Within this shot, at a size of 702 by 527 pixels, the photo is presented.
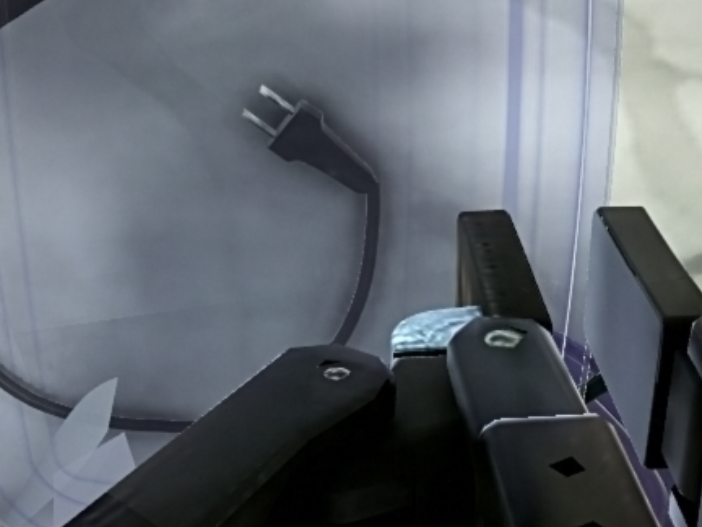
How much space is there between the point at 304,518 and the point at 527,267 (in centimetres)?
4.5

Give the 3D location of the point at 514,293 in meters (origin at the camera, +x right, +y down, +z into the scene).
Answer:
(0.020, 0.004, 0.141)

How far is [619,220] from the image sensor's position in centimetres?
16.1

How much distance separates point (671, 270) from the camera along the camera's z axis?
146 millimetres

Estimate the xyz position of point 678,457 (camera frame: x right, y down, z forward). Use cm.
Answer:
(3.8, 2.3, 13.3)

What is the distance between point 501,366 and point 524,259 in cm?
3.4

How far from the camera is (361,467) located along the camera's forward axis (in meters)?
0.118

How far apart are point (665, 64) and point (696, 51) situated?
12 mm

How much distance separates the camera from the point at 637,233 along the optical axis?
157 millimetres

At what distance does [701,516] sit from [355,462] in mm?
39

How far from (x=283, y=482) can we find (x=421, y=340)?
1.34 inches

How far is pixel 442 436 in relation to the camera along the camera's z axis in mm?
120

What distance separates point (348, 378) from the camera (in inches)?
4.67

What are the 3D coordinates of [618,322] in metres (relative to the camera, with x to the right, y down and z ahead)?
(0.036, 0.008, 0.154)

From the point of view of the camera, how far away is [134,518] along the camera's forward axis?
0.098m

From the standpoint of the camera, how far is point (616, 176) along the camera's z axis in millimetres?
472

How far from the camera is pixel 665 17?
44.3 cm
